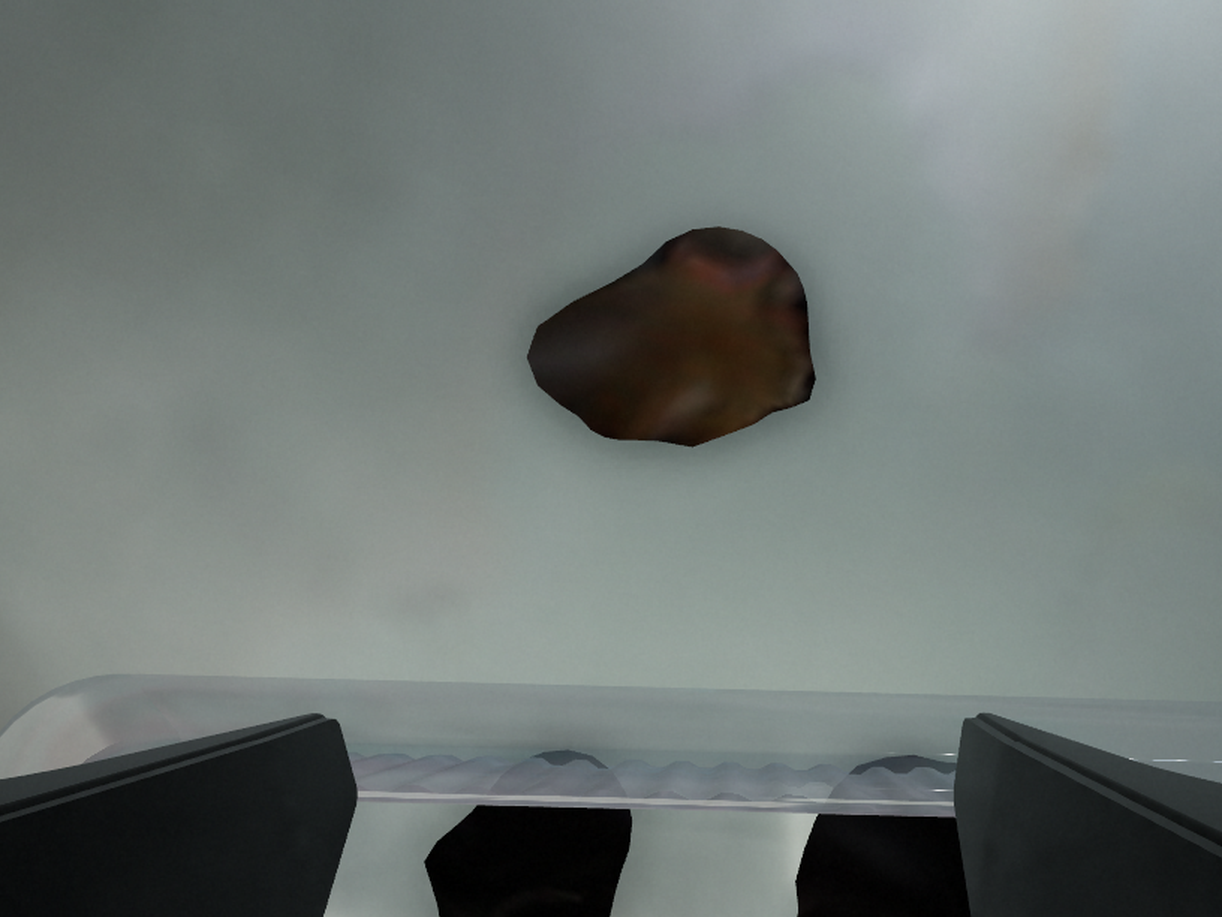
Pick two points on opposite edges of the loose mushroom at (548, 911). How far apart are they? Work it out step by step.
Real span ≈ 2.4 cm
Endpoints: (437, 908), (610, 913)
Span in pixels = √((610 - 437)² + (913 - 908)²) = 173 px
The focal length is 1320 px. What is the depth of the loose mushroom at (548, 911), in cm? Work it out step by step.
Depth = focal length · real span / span in pixels = 1320 · 2.4 / 173 = 18.3 cm
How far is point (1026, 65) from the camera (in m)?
0.17
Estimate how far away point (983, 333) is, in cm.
18.3
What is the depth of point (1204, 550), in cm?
18.9
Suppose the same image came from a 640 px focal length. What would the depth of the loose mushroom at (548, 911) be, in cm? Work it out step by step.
Depth = focal length · real span / span in pixels = 640 · 2.4 / 173 = 8.9 cm
